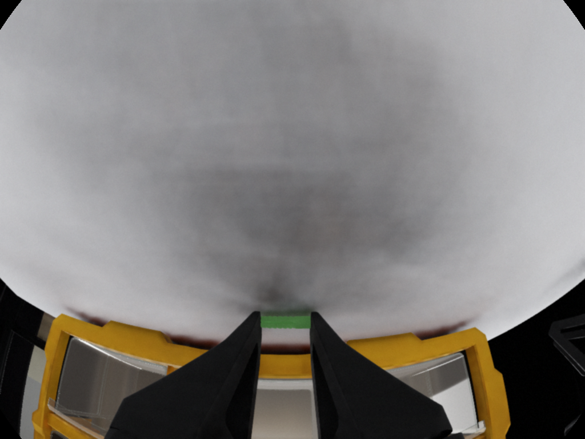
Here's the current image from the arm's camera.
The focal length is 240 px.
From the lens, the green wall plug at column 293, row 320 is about 10 cm away.
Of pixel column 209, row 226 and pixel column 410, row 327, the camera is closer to pixel column 209, row 226.
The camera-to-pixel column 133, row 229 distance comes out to 6 cm.
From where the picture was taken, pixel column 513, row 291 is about 12 cm away.
